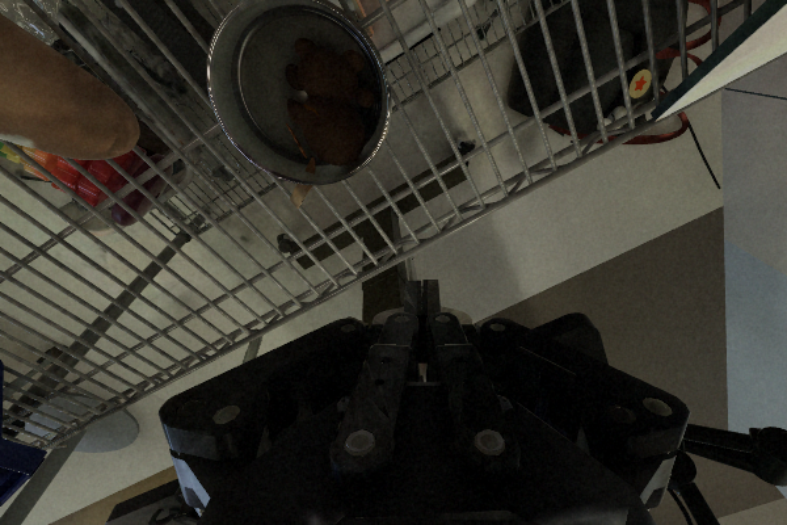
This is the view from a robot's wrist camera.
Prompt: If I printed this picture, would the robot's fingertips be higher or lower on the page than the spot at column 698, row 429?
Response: In the picture, the robot's fingertips appear higher than the spot at column 698, row 429.

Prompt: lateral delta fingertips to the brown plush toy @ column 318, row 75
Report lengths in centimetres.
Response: My estimate is 5.6 centimetres to the left.

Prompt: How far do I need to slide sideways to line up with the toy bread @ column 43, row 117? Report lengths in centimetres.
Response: It comes to 17.6 centimetres to the left.

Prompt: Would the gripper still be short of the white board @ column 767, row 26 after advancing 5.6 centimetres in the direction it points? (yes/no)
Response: No.

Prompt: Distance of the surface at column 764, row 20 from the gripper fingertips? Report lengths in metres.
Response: roughly 0.186 metres

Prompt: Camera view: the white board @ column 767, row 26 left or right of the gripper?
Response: The white board @ column 767, row 26? right.

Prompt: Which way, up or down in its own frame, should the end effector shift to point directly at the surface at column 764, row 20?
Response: Shift up.

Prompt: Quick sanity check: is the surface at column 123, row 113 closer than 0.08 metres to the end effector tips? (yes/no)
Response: No.

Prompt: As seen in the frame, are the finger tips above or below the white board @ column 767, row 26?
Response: In the frame, the finger tips are below the white board @ column 767, row 26.

